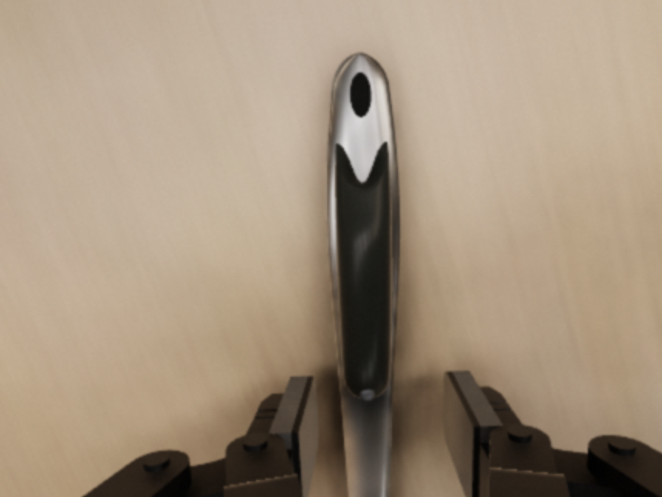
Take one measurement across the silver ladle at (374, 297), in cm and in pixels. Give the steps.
Actual size: about 1.9 cm
Endpoints: (331, 297), (398, 297)
Apparent size = 398 - 331 = 67 px
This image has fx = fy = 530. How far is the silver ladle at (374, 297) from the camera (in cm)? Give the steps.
Depth = focal length * actual size / apparent size = 530 * 1.9 / 67 = 15.0 cm
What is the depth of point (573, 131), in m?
0.15
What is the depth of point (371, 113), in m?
0.14
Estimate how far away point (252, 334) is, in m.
0.16
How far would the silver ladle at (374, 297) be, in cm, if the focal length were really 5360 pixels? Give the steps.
Depth = focal length * actual size / apparent size = 5360 * 1.9 / 67 = 152.0 cm
